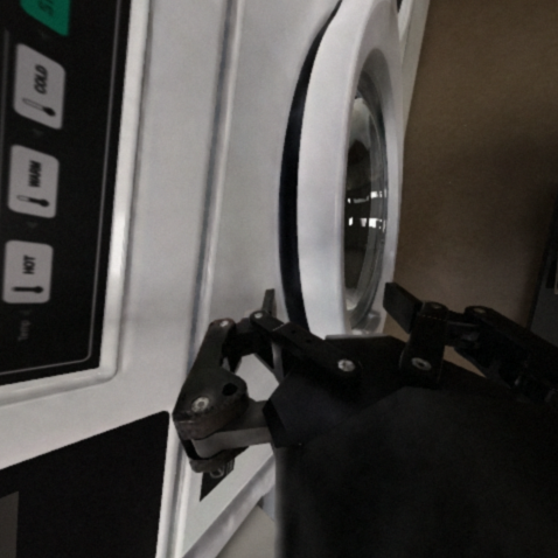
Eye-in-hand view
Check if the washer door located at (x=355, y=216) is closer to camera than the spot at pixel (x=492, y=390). No.
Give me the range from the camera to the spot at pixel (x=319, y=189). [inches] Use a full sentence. Along the camera's viewing axis, the spot at pixel (x=319, y=189) is 6.7 in out.
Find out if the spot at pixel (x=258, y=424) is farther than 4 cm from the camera Yes.
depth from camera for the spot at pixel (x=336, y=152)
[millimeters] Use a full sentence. The camera is separated from the spot at pixel (x=336, y=152) by 162 mm.
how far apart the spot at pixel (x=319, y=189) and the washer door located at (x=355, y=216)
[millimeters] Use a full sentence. The distance separating the spot at pixel (x=319, y=189) and the washer door located at (x=355, y=216) is roughly 389 mm.
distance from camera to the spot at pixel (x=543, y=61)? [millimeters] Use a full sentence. From where the picture was taken, the spot at pixel (x=543, y=61) is about 633 mm away.
